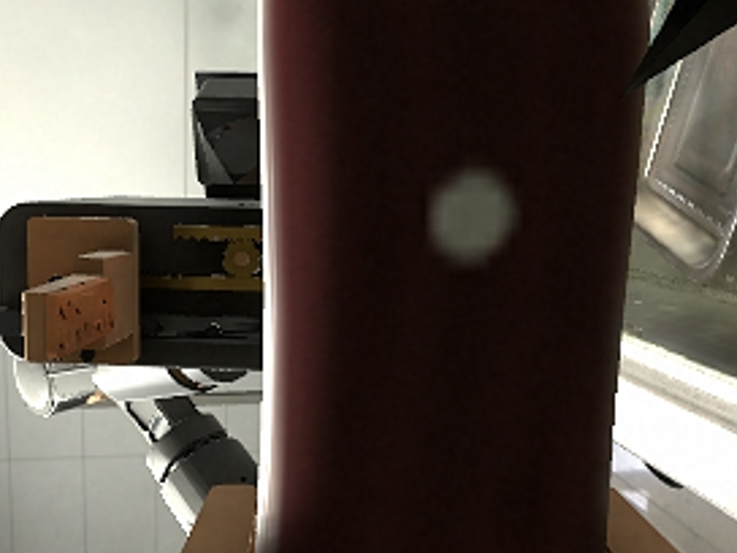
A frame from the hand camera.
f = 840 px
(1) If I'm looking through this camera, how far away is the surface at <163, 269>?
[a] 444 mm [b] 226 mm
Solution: b
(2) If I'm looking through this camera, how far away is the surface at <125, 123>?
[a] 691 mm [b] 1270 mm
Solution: b
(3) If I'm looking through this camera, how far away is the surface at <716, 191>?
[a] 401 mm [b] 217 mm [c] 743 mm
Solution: c
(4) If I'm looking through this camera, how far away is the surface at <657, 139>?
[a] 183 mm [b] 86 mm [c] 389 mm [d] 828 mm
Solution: d
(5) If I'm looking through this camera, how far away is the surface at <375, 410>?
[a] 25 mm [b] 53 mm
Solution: b
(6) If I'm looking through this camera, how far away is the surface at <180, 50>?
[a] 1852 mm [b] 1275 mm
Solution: b
